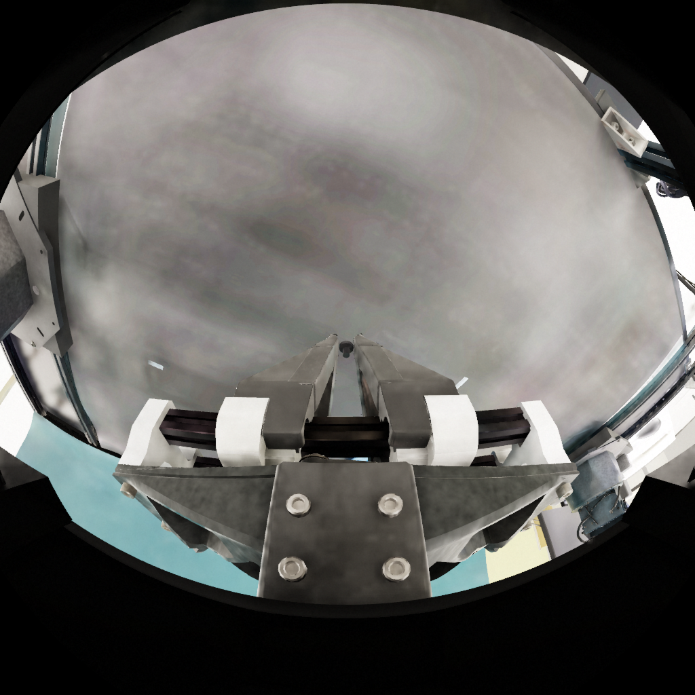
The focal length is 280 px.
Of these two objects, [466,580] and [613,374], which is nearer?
[613,374]

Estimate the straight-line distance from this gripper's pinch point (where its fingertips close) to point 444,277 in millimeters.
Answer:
94

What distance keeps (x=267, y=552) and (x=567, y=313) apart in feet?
0.964

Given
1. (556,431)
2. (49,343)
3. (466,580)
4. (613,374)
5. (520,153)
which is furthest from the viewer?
(466,580)

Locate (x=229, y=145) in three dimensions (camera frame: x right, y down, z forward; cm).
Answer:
(-7.2, -12.4, 13.3)

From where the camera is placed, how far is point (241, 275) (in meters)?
0.194

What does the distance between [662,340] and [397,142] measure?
0.472m

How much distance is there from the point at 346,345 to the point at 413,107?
150 mm

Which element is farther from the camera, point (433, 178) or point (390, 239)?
point (390, 239)

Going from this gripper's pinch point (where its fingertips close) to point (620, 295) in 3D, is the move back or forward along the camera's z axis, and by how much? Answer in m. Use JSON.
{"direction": "forward", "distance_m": 0.034}

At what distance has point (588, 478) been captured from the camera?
13.71 inches

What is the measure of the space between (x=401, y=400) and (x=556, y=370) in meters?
0.292

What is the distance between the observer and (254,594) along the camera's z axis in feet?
1.177

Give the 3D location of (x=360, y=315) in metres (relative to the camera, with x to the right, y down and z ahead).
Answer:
(0.010, -0.024, 0.219)

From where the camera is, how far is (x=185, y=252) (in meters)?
0.178

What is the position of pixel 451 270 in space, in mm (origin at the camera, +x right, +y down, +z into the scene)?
(76, -56, 193)

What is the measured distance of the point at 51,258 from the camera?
0.421 ft

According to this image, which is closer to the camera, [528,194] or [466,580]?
[528,194]

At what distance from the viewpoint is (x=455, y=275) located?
195 mm

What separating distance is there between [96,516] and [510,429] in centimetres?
60.9

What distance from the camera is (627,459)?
379 mm

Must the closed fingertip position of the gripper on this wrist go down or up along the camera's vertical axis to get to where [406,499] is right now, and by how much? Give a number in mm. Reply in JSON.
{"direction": "down", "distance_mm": 30}

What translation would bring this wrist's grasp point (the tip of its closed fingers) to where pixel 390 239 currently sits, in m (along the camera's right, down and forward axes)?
(0.030, -0.070, 0.015)

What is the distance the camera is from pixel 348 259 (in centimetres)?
18.8

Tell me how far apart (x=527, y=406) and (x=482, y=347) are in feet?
0.546

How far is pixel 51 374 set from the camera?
0.881 ft

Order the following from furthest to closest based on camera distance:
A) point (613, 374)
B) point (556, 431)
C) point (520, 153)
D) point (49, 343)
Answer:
point (613, 374) > point (49, 343) > point (520, 153) > point (556, 431)
